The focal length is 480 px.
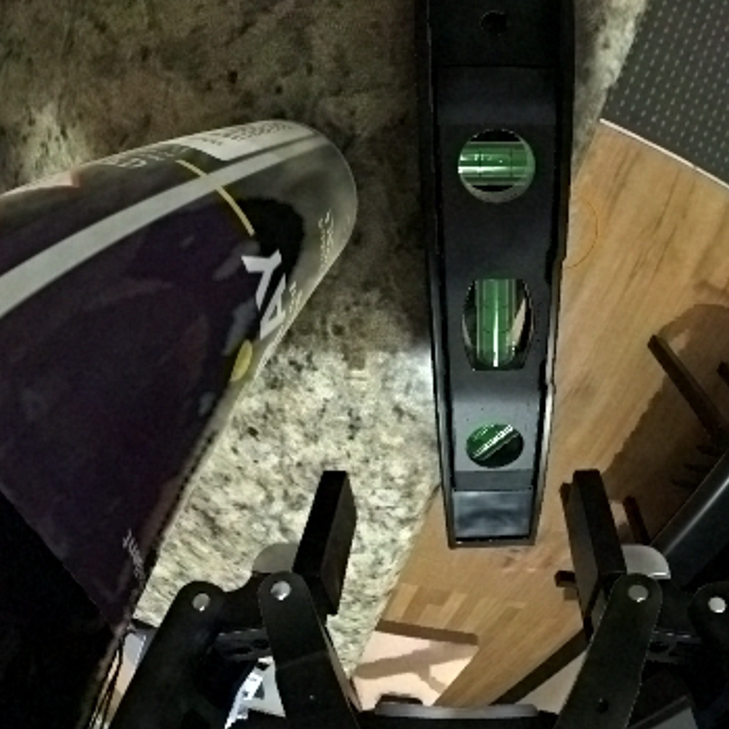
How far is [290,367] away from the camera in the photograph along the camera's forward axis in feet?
0.57

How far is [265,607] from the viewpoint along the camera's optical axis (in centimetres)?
9.4

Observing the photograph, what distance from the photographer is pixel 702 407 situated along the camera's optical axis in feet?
2.48

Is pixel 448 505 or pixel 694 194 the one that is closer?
pixel 448 505

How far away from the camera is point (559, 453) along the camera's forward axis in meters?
1.24

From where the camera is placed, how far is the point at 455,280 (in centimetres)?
13.0

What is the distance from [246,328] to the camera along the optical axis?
68mm

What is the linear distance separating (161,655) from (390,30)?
0.535ft

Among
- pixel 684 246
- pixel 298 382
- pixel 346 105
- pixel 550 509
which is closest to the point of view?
pixel 346 105

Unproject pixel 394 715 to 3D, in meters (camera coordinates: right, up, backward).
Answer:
(0.002, -0.065, -0.072)

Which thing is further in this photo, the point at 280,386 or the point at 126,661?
the point at 126,661

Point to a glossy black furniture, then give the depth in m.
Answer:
(700, 559), 0.785 m

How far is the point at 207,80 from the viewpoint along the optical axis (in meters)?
0.12

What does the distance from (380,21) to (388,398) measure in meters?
0.13

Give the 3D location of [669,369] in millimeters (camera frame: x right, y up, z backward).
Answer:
(671, -12, -897)

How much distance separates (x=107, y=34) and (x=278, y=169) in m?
0.11

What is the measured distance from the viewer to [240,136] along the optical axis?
92mm

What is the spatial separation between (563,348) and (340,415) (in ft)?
3.33
